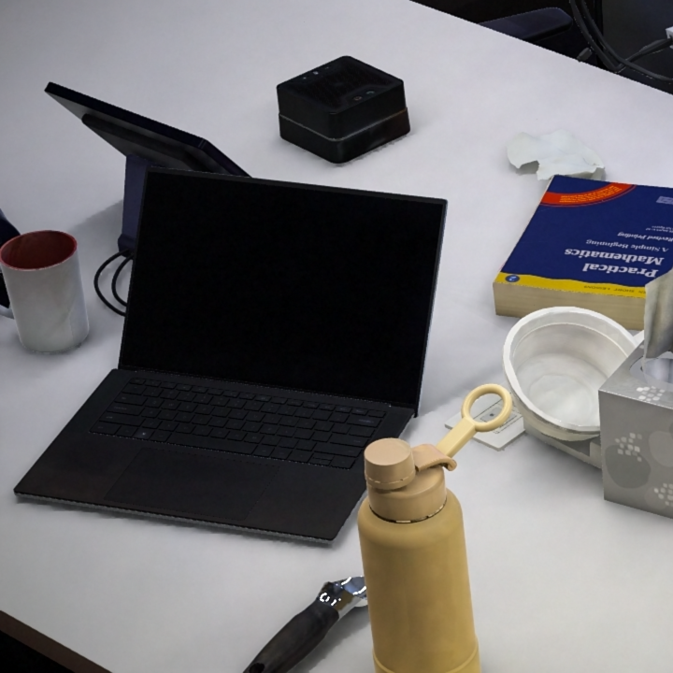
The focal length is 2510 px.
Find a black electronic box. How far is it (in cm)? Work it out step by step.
Position in the image: (347, 115)
Edge pixels: (280, 137), (403, 83)
Span in the image = sqrt((403 - 280)**2 + (137 - 83)**2) = 134 px
Physical span ~ 17.1 cm
Depth = focal length * physical span / span in the image = 2510 * 17.1 / 134 = 320.3 cm
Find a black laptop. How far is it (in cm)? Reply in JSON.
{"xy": [325, 351], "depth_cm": 261.0}
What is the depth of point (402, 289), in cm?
259.2
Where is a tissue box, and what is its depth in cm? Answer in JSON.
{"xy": [661, 427], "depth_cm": 235.7}
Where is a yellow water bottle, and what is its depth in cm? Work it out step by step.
Position in the image: (413, 602)
Edge pixels: (366, 591), (469, 578)
Span in the image = sqrt((469 - 366)**2 + (591 - 578)**2) = 104 px
Physical span ~ 8.8 cm
Depth = focal length * physical span / span in the image = 2510 * 8.8 / 104 = 212.4 cm
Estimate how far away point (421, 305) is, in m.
2.586
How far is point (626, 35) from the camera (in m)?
3.445
